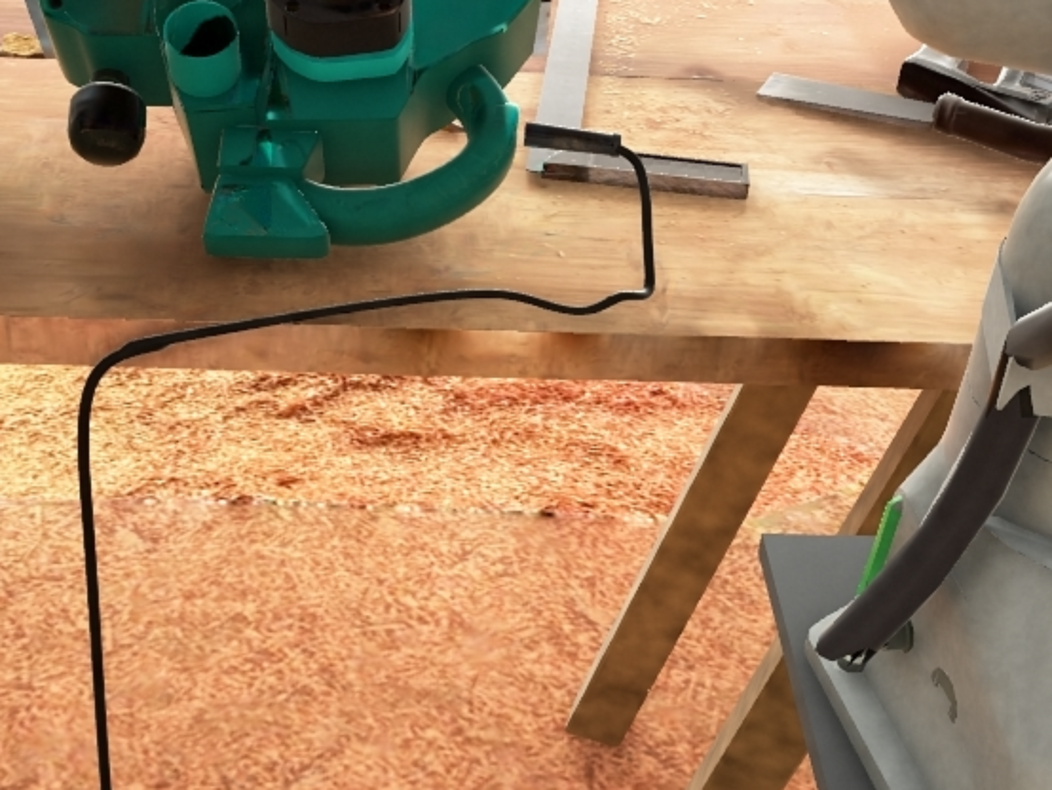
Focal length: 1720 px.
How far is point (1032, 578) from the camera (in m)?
0.633
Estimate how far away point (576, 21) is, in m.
1.238
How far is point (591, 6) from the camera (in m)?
1.261
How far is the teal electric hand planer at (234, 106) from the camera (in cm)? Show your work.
Physical size ≈ 26.7 cm
Edges: (66, 130), (521, 66)
Apparent size = √((521 - 66)² + (130 - 66)²) = 459 px
Depth = focal length · physical size / apparent size = 1720 · 26.7 / 459 = 100.1 cm
